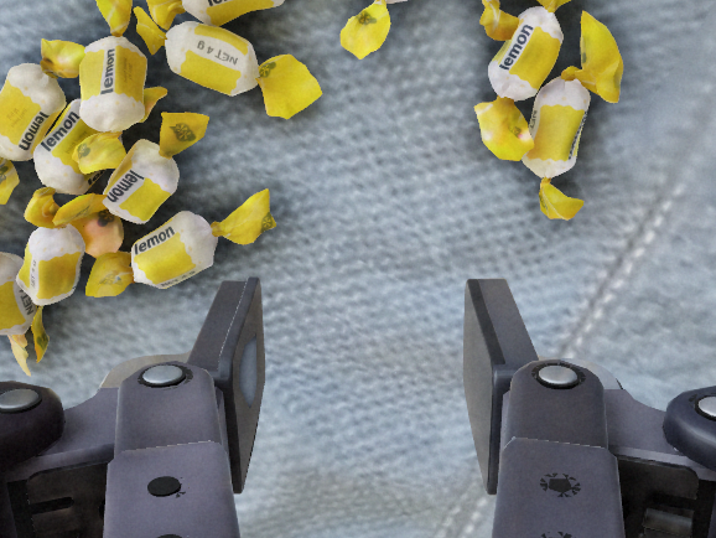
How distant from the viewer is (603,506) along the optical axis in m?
0.08

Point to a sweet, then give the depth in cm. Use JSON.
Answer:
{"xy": [603, 58], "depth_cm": 22.8}

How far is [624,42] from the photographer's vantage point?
24.0 centimetres

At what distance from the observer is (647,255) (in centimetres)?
26.5

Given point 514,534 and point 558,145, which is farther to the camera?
point 558,145

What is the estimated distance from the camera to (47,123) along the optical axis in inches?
9.33

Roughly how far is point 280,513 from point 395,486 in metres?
0.04

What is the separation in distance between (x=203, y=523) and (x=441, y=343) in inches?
7.69

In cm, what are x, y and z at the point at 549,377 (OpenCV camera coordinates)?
(2.4, 1.4, 11.0)

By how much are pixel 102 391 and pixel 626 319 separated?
19.4cm

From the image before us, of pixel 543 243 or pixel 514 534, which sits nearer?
pixel 514 534

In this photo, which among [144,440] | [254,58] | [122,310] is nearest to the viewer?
[144,440]

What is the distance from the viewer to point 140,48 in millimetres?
238

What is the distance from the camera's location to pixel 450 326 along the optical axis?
0.875ft

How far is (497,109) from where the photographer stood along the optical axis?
235 mm

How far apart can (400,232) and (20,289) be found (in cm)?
11.2

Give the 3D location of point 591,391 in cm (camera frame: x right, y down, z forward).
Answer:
(2.9, 1.5, 10.8)

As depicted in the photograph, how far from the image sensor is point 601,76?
9.02 inches
